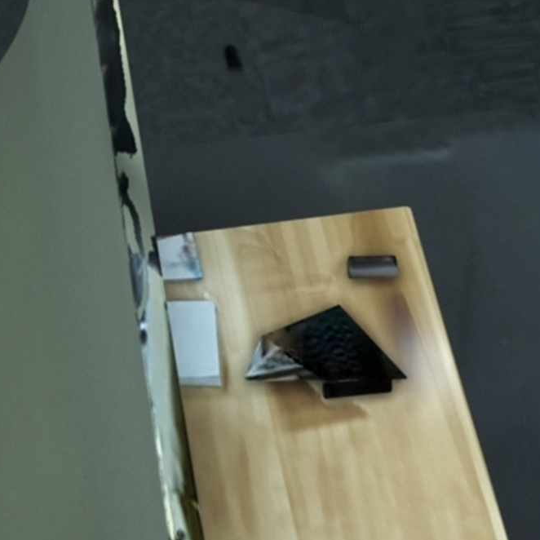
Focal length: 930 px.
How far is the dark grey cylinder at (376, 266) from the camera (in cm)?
176.7
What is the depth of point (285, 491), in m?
1.616
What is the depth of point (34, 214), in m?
1.909
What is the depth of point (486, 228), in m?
3.021
